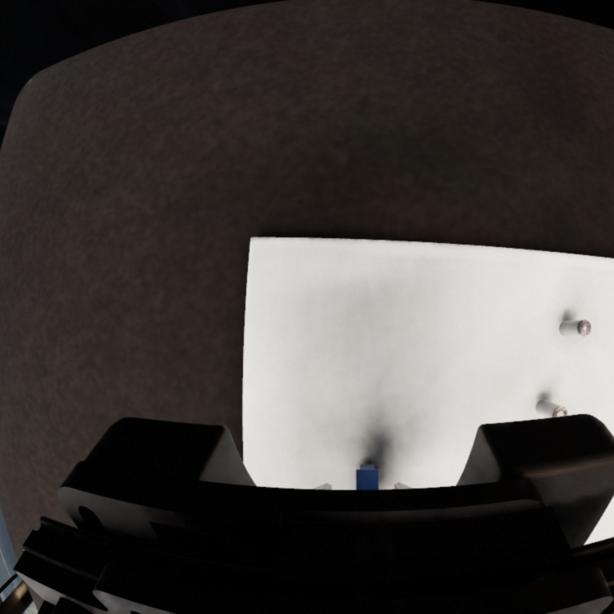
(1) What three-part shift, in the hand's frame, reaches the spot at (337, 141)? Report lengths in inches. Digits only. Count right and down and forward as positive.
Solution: -0.5, -5.3, +3.7
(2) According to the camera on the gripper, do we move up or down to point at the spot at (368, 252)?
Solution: up
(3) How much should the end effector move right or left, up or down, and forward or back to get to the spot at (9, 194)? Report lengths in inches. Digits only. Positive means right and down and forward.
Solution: -10.1, -5.2, +3.7
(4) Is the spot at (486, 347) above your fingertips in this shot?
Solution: yes
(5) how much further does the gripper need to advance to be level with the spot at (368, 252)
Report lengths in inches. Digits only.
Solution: 2.5
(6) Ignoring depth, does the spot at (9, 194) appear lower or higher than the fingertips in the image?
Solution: higher
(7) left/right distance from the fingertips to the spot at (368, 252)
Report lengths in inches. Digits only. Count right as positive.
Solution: +0.1
